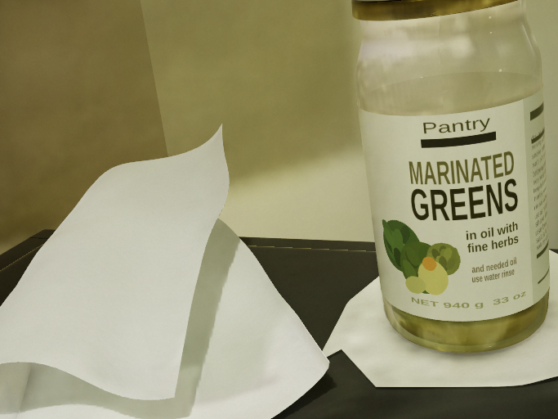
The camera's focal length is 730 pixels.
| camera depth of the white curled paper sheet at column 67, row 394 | 14.8 inches |
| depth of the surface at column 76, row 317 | 13.8 inches |
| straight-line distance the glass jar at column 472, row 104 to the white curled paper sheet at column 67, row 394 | 9.7 inches |
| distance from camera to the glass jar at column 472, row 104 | 12.6 inches |
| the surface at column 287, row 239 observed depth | 22.0 inches |
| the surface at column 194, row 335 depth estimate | 16.7 inches |
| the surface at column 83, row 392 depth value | 14.9 inches |
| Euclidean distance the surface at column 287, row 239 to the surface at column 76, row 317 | 9.1 inches |
